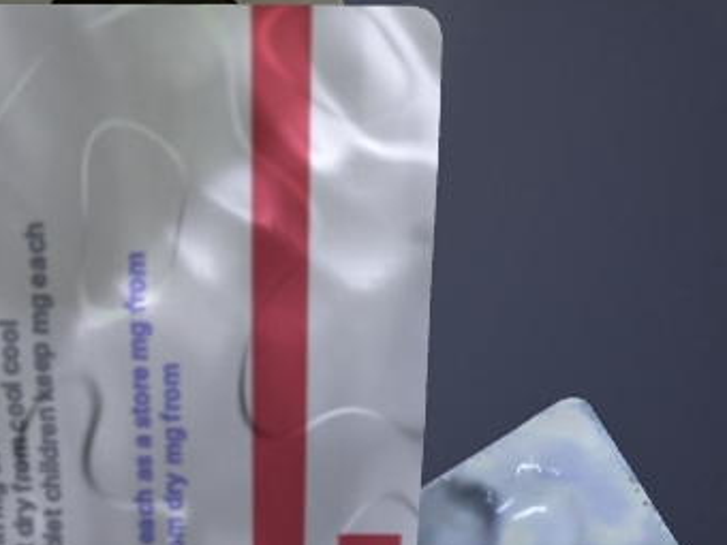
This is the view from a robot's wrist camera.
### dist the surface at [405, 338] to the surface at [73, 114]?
roughly 4.1cm

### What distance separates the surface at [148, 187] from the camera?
roughly 7.6cm

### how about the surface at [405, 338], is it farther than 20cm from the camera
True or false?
false

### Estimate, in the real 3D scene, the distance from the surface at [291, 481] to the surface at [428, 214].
roughly 3.2cm

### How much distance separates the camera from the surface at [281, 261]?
roughly 7.8cm

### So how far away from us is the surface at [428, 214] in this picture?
roughly 8.0cm

